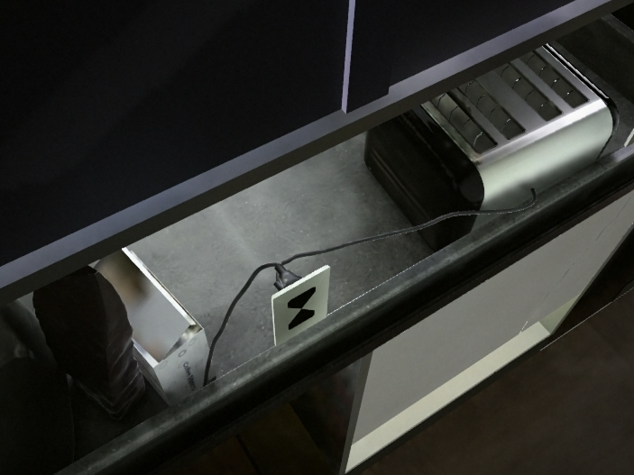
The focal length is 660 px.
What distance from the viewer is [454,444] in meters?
1.695

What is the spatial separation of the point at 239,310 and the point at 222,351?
0.064 m

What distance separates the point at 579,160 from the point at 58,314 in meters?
0.708

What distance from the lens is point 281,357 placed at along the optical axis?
784mm

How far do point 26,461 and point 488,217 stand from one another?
641 millimetres

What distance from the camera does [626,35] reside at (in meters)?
1.114

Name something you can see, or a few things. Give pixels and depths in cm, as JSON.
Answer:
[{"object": "outlet", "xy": [303, 312], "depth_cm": 70.9}, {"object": "dark brown bag", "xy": [101, 347], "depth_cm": 69.1}]

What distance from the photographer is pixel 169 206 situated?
0.438m

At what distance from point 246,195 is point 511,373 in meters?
1.089

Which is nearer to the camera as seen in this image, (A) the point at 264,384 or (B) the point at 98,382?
(B) the point at 98,382

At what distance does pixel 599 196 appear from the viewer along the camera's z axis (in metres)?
1.037

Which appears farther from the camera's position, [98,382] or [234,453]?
[234,453]

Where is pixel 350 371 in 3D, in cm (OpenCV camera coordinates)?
(5.1, 20.7, 101.9)

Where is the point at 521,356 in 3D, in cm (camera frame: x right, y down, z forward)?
(53.3, 31.0, 172.8)

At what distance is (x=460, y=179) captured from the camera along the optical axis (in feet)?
2.766

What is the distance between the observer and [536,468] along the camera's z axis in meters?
1.668

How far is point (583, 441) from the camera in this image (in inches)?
67.23

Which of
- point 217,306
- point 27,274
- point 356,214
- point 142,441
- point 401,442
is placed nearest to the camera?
point 27,274
